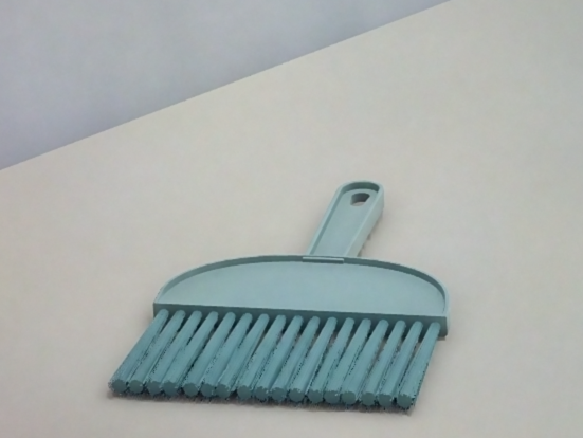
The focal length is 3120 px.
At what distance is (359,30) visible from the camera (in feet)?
5.08

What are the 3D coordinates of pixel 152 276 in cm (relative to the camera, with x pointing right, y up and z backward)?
(-5.7, -2.4, -128.6)

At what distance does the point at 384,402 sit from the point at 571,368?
0.08m

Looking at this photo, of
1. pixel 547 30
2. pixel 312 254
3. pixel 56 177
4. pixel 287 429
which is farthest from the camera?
pixel 547 30

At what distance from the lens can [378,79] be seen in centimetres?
148.6

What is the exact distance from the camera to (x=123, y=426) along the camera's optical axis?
1160mm

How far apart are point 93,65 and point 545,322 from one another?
302 millimetres

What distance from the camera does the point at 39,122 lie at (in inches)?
55.78

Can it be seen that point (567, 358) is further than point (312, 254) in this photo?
No

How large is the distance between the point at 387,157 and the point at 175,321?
0.20m

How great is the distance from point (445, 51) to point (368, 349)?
0.35m

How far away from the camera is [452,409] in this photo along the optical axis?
1158 millimetres

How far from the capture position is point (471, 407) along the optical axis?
1.16 metres

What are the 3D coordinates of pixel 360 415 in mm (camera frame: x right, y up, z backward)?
(26, -73, -1158)

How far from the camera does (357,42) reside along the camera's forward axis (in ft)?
5.04

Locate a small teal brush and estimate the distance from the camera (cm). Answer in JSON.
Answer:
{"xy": [390, 290], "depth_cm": 123.7}

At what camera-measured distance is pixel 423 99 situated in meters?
1.46

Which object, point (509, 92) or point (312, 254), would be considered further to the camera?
point (509, 92)
